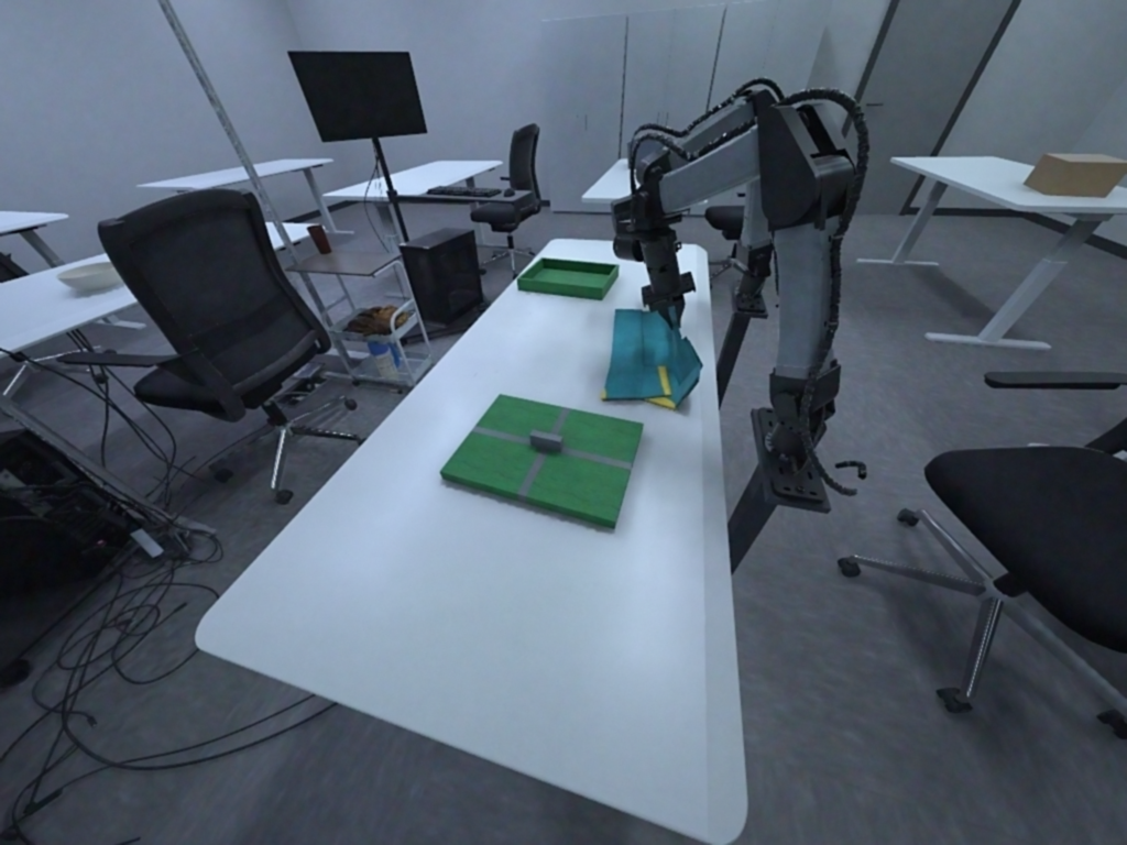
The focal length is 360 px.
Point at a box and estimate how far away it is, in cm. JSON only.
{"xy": [571, 285], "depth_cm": 109.6}
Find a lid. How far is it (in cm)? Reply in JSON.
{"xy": [518, 443], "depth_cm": 63.1}
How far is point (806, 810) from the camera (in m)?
0.829
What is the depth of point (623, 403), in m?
0.735
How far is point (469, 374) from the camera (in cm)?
83.0
